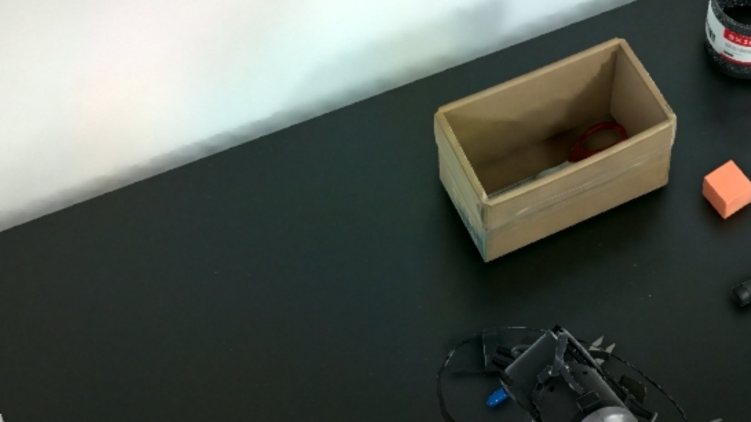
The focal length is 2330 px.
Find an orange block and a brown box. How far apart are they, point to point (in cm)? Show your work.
Orange block: at (731, 182), depth ≈ 220.2 cm
Brown box: at (539, 126), depth ≈ 222.8 cm
Difference in the image plane ≈ 18.8 cm
Depth difference = 222.8 - 220.2 = 2.6 cm
Total distance = sqrt(difference in the image plane^2 + depth difference^2) = sqrt(18.8^2 + 2.6^2) = 19.0 cm
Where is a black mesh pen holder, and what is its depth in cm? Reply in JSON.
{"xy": [732, 29], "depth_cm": 222.3}
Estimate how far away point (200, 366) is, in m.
2.149
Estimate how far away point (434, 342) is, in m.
2.160
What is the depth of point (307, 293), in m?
2.184
